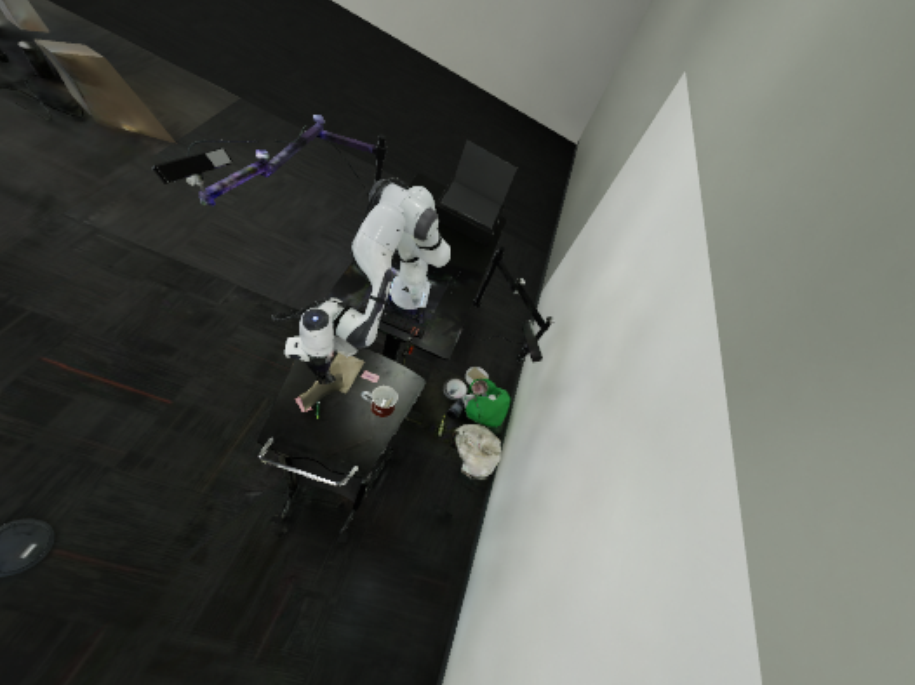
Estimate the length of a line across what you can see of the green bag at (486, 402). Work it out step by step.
Actual size ≈ 32.0 cm
Edge pixels: (468, 392), (506, 414)
Size in pixels = sqrt((506 - 468)^2 + (414 - 392)^2) = 44 px
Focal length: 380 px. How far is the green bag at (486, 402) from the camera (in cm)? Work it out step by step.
Depth = focal length * actual size / size in pixels = 380 * 32.0 / 44 = 276.4 cm
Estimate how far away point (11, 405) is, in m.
1.828
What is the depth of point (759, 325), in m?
0.839
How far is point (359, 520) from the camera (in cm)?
216.9
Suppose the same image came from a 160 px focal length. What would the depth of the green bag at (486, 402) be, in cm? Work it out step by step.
Depth = focal length * actual size / size in pixels = 160 * 32.0 / 44 = 116.4 cm
